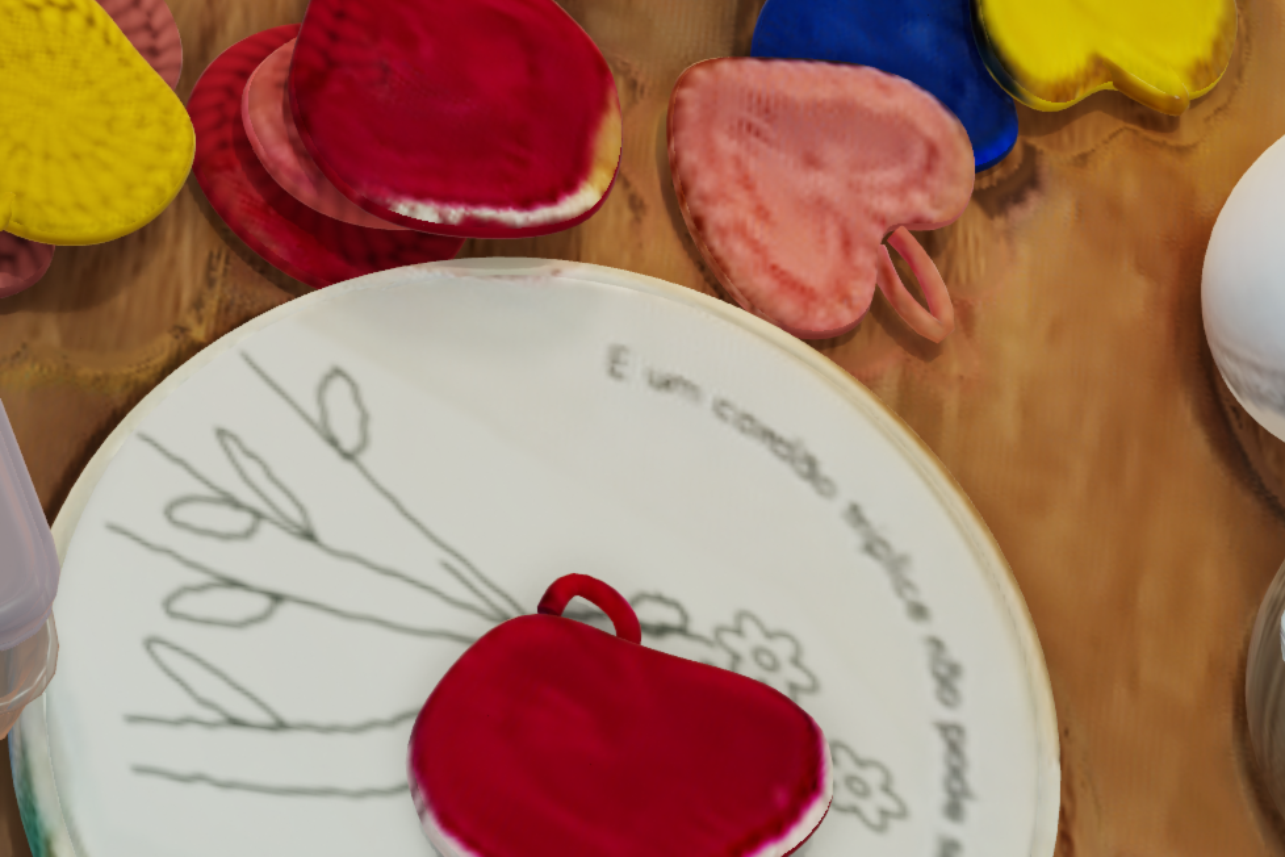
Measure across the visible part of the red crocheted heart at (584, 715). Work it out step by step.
True size ≈ 5.8 cm
Edge pixels: (417, 715), (810, 715)
Size in the image = 810 − 417 = 393 px
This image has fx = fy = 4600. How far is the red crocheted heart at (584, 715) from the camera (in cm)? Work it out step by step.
Distance = focal length × true size ÷ size in the image = 4600 × 5.8 ÷ 393 = 67.9 cm
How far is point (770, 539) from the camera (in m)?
0.71
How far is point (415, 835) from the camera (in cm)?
66.0
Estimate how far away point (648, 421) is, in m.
0.71
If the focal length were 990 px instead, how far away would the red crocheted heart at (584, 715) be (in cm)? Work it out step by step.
Distance = focal length × true size ÷ size in the image = 990 × 5.8 ÷ 393 = 14.6 cm
